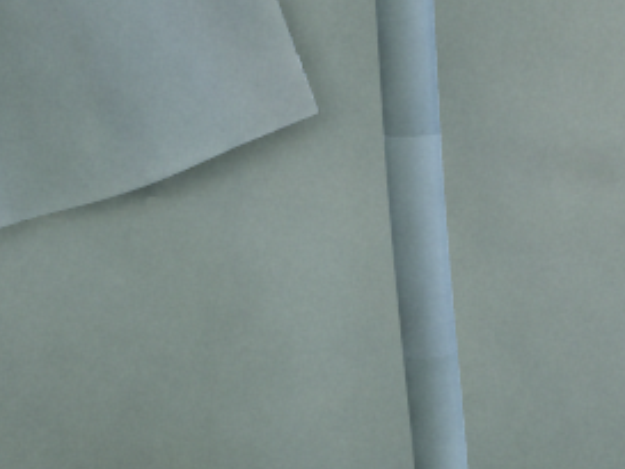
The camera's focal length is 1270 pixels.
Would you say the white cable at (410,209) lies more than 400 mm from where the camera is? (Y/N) N
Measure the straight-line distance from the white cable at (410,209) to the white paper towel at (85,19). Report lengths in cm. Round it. 9 cm
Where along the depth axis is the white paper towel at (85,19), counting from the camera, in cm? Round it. 26 cm
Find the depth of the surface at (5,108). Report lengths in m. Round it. 0.27 m
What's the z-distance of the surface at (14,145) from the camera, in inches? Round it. 11 in
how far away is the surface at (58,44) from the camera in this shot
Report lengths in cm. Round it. 26 cm
